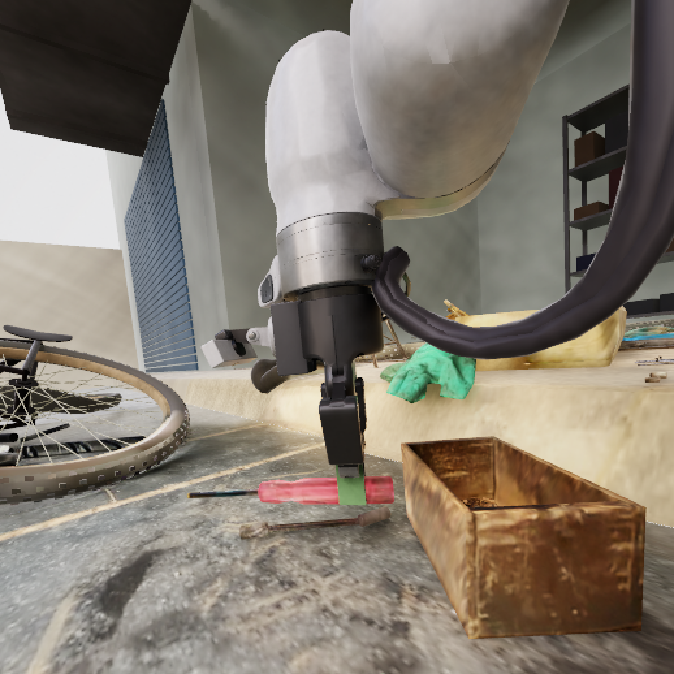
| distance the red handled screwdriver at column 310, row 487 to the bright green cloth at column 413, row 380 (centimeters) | 32.5 |
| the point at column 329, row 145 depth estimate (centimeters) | 26.3 |
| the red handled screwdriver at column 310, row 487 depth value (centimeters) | 28.9 |
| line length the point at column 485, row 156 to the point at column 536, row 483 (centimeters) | 27.2 |
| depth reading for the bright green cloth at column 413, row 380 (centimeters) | 57.4 |
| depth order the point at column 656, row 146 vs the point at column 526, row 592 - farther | point at column 526, row 592 |
